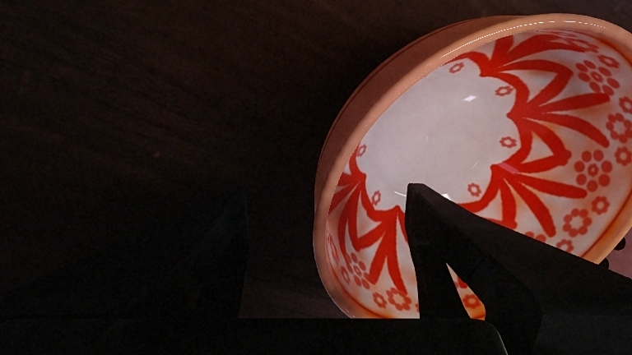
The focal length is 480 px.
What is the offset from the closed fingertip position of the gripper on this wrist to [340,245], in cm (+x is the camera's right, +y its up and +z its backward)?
(0.5, -1.4, -2.0)

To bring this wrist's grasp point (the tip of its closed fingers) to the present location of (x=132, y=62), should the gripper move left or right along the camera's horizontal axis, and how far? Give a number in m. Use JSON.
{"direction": "left", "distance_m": 0.062}

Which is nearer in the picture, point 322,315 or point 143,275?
point 143,275

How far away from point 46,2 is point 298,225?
0.120 meters

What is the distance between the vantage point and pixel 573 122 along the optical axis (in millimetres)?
170

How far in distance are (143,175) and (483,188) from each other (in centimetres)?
13.2

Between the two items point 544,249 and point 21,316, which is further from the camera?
point 544,249

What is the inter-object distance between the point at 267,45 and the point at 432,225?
8.5cm

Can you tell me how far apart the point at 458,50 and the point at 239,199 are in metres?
0.068

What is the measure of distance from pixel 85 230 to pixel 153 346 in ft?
0.447

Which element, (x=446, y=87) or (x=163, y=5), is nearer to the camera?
(x=163, y=5)

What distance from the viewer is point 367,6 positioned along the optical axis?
16.2 centimetres

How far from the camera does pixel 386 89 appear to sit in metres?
0.116

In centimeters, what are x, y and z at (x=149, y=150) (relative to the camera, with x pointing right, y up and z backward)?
(-5.9, 0.9, -16.9)

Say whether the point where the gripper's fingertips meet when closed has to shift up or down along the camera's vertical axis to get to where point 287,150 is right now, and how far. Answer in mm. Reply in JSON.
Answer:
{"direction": "up", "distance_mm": 20}

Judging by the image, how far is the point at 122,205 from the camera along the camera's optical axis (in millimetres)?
178

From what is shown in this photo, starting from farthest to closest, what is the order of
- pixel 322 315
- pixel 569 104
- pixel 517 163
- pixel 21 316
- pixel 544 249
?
1. pixel 322 315
2. pixel 517 163
3. pixel 569 104
4. pixel 544 249
5. pixel 21 316

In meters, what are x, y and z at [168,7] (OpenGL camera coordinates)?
(-0.045, 0.052, -0.146)

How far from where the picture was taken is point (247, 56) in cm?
16.0

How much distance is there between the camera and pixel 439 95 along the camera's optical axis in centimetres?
17.4

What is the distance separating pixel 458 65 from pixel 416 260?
0.070 meters

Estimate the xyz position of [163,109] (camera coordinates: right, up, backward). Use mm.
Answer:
(-52, 23, -163)

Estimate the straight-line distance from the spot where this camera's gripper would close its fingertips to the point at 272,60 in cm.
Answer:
5.6

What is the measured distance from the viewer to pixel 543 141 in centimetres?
18.0

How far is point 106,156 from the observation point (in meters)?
0.167

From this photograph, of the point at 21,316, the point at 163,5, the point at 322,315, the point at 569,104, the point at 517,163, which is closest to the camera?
the point at 21,316

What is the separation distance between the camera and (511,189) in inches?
7.51
